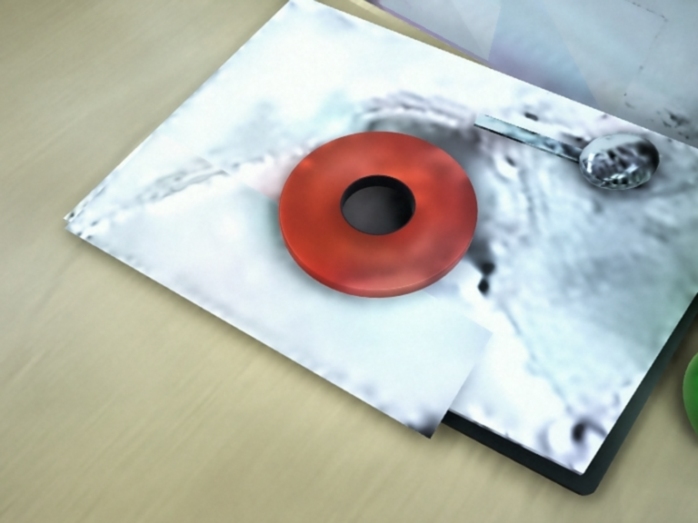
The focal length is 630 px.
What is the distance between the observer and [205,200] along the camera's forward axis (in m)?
0.321

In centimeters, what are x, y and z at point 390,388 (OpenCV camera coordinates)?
(1.8, 5.5, 27.2)

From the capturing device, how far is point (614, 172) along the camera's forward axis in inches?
12.39

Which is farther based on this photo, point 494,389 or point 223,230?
point 223,230

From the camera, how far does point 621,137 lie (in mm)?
324

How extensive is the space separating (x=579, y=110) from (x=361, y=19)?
144 millimetres

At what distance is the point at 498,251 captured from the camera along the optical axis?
30.7cm

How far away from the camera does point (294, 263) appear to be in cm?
30.3

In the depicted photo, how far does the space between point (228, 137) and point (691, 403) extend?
0.851 feet

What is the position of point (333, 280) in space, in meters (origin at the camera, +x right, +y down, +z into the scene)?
(-0.007, 0.009, 0.290)

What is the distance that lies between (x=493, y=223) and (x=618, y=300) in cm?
6.9

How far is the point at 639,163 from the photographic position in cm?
31.6

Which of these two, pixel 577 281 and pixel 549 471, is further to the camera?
pixel 577 281

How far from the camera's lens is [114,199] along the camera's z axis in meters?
0.322

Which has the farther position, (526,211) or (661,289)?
(526,211)

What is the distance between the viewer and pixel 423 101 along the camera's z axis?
35.6 centimetres

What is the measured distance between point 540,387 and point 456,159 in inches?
5.07
